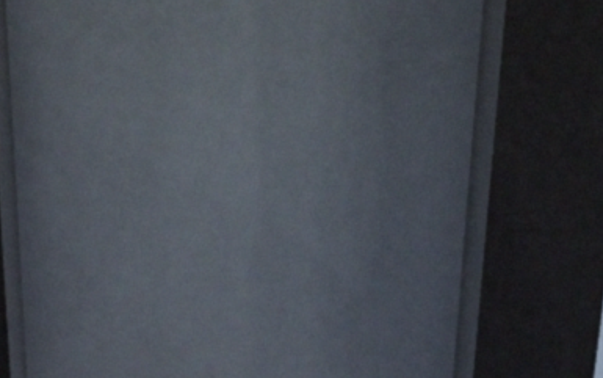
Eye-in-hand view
[request] depth of the point at (408, 308)
[reply] about 33 mm
[request] How far do you reckon the point at (508, 8) is from the point at (157, 146)?
[reply] about 9 mm
[request] I want to know how far the point at (157, 146) is from the camera.
[reply] about 31 mm
[request] From this vantage point, how far off is the point at (126, 46)?
[reply] about 30 mm
[request] The point at (13, 334) — depth?
[reply] about 31 mm
[request] I'd like the distance from the camera to the point at (119, 322).
[reply] about 33 mm
[request] How far is the point at (119, 322) away from the point at (408, 308)?
[reply] about 8 mm
[request] Distance, the point at (13, 334) to the point at (353, 76)?
[reply] about 11 mm
